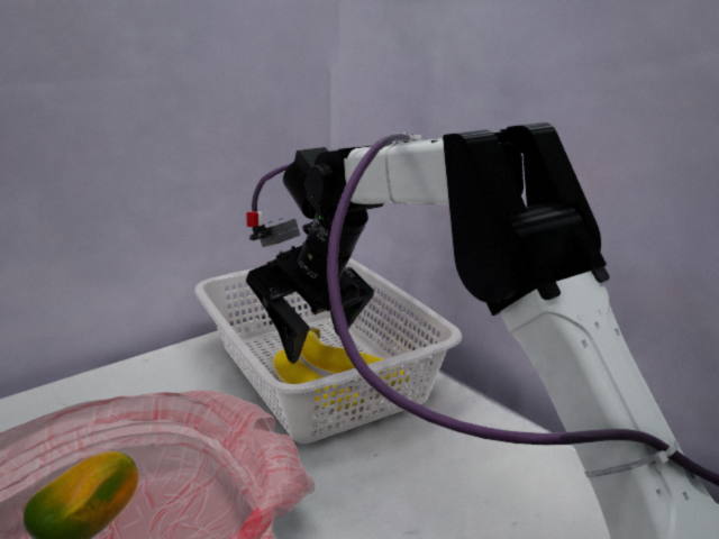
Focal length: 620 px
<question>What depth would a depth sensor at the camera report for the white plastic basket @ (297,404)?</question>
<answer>28 inches</answer>
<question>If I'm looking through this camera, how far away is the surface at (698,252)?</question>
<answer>25 inches</answer>
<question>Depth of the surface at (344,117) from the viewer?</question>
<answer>42 inches</answer>
